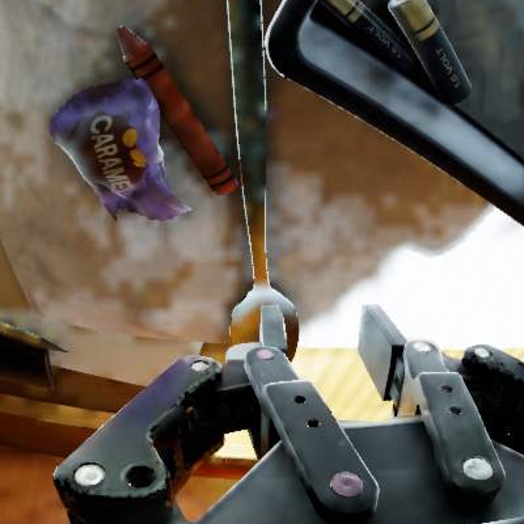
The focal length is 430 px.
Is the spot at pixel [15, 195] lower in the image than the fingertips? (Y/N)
N.

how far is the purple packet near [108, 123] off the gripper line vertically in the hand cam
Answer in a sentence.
I'd say 3.2 inches up.

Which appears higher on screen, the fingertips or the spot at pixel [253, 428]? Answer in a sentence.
The fingertips are higher in the photo.

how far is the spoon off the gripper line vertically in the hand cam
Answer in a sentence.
I'd say 4.6 inches up.

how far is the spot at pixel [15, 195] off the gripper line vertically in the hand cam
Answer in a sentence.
I'd say 2.0 inches up.

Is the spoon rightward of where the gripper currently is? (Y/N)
N

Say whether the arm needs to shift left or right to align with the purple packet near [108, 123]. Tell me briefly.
Easy: left.

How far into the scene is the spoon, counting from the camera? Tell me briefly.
5.5 inches or so.

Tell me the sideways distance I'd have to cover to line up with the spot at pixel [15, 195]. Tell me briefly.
Looks like 5.6 inches to the left.

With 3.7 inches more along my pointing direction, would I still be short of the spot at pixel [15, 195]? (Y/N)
N

